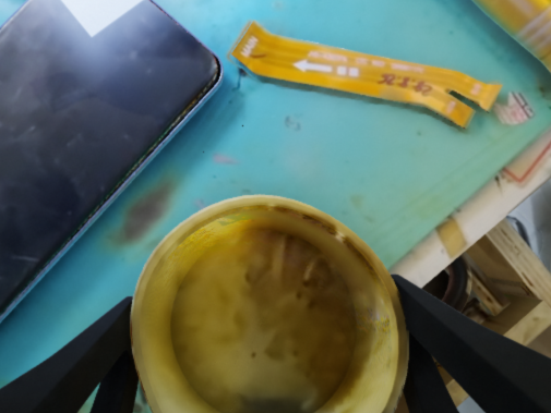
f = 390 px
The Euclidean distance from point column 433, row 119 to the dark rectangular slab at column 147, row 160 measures 11.3 cm.
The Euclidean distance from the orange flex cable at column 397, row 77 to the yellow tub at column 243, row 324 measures 11.1 cm.
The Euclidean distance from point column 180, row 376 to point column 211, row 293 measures 2.6 cm.
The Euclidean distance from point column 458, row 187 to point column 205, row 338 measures 11.1 cm.
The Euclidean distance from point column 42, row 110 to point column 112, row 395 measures 10.6 cm.
